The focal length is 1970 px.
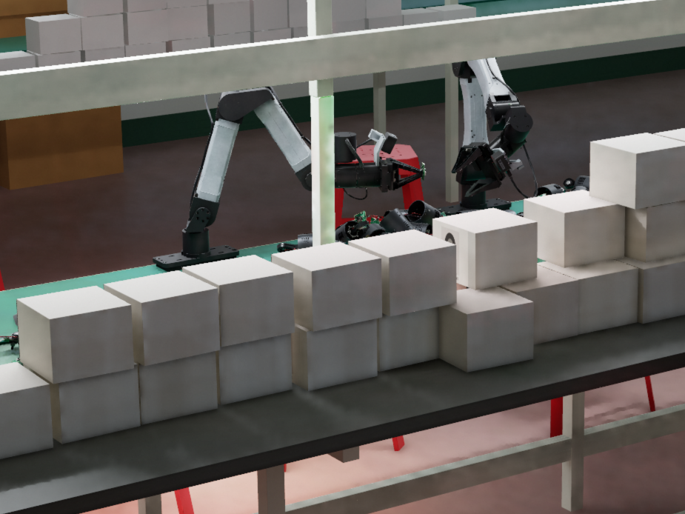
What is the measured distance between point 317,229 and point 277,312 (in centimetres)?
78.8

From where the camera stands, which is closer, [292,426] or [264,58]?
[292,426]

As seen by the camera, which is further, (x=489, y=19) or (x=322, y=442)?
(x=489, y=19)

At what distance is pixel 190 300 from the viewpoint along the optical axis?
139.78 inches

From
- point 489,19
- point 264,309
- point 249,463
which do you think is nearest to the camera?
point 249,463

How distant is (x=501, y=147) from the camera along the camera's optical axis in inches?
183.56

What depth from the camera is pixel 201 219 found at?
4.554 metres

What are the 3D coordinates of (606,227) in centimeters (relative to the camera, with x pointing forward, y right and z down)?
(413.0, 55.3, -6.1)

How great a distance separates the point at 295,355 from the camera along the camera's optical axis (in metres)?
3.764

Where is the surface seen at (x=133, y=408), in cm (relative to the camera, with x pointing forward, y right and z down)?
(355.8, -37.7, 27.3)

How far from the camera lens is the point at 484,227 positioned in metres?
3.969

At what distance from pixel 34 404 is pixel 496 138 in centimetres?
162.9

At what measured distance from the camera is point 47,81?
3958 mm

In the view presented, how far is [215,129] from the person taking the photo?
4.519 metres

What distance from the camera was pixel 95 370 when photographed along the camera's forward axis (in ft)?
11.412

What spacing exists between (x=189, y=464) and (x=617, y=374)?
3.055 ft

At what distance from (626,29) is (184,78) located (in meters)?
1.194
